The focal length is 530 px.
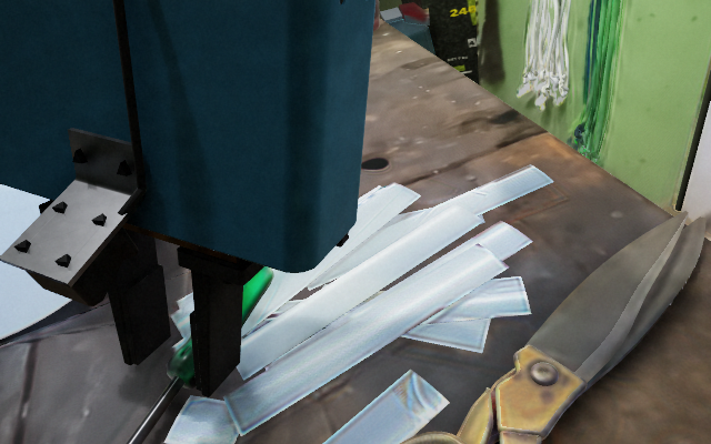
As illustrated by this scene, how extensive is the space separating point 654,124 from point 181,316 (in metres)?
1.71

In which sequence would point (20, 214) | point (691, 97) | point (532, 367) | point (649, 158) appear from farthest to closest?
point (649, 158)
point (691, 97)
point (20, 214)
point (532, 367)

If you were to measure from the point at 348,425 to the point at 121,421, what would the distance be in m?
0.11

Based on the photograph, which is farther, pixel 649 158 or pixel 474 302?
pixel 649 158

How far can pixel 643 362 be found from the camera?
214 mm

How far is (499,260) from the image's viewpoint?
10.27 inches

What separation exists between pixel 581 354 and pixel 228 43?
6.91 inches

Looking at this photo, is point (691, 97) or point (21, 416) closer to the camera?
point (21, 416)

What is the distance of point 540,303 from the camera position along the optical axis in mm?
246

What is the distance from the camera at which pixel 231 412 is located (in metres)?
0.23

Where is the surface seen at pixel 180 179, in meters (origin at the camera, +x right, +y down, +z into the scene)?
(-0.053, -0.013, 0.161)

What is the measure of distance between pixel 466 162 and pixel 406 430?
190 mm

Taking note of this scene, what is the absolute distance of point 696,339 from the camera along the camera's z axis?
21.7 cm

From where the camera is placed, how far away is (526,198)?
307 millimetres

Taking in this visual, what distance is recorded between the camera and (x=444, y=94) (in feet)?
1.39

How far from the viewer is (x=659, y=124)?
5.237 feet

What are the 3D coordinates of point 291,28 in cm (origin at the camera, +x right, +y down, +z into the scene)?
(-1.5, -4.6, 12.7)

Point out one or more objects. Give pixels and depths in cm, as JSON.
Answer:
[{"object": "scissors", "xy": [659, 275], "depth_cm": 23.8}, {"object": "green handled screwdriver", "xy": [183, 375], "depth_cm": 23.3}, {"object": "white strip", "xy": [264, 345], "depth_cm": 24.9}]
